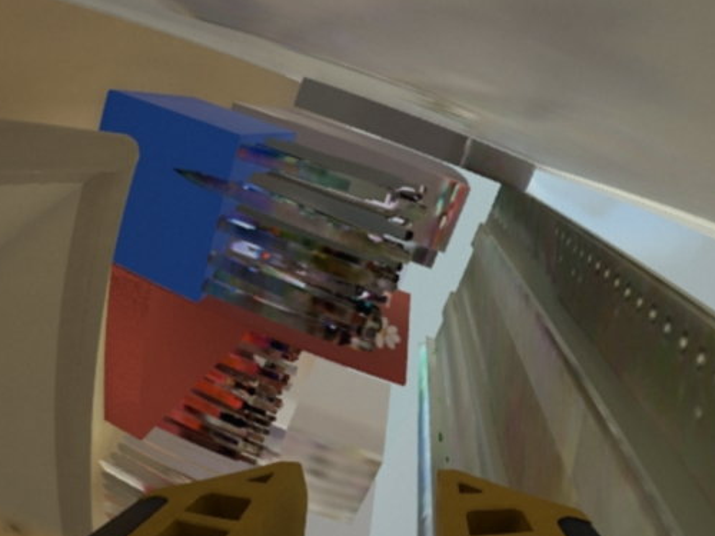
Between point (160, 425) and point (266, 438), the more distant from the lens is point (266, 438).
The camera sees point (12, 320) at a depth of 12 cm.
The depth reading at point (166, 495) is 7 cm.
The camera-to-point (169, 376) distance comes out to 29 cm.
